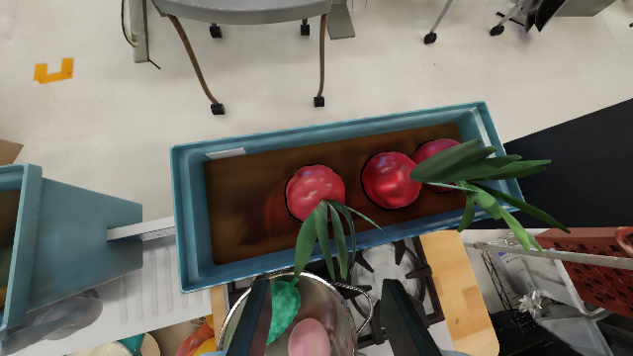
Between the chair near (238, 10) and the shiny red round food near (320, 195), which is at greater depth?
the chair
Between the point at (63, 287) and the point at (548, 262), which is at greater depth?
the point at (548, 262)
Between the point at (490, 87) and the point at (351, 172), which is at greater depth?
the point at (490, 87)
